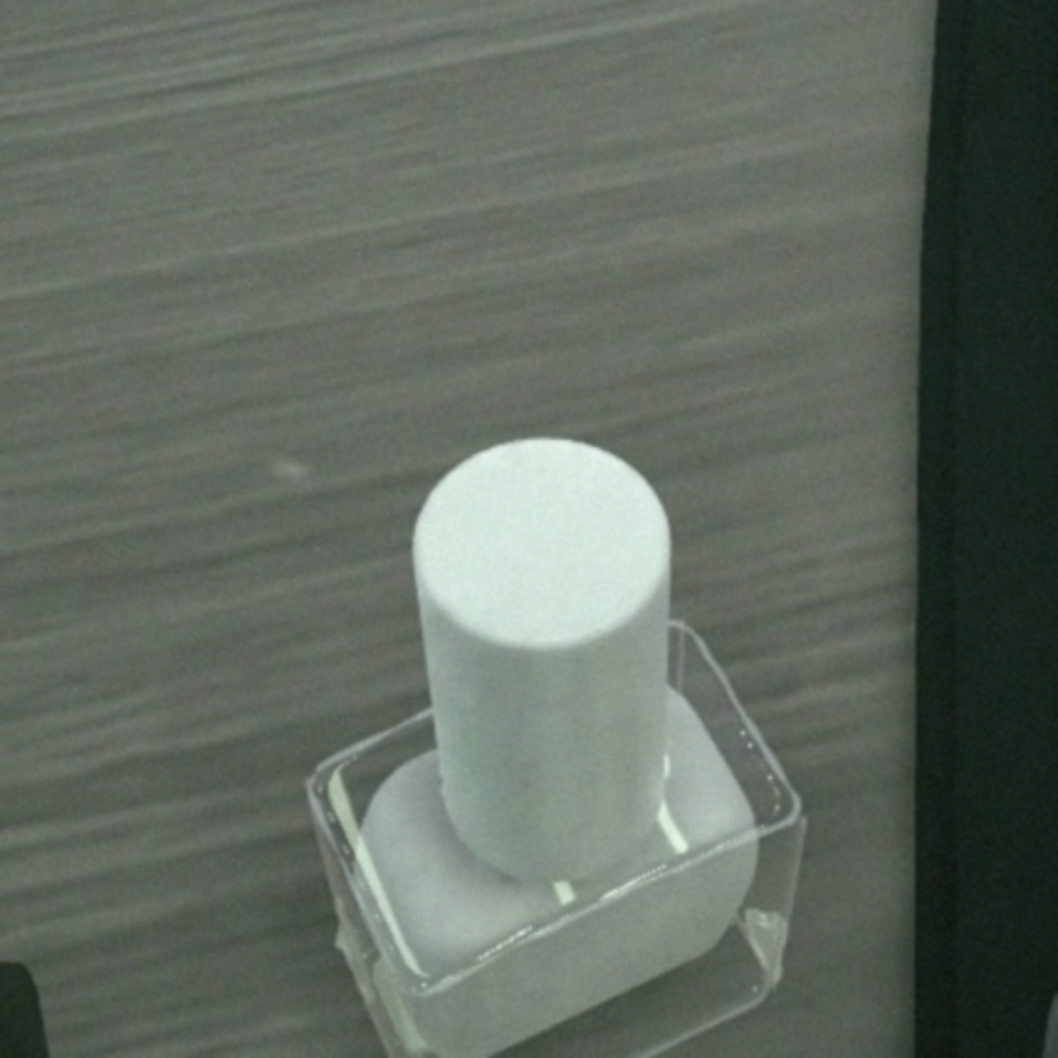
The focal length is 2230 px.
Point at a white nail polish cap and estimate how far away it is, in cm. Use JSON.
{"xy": [517, 577], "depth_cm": 13.4}
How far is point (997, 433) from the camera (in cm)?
21.7
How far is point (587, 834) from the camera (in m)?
0.15
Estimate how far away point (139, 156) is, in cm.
24.7
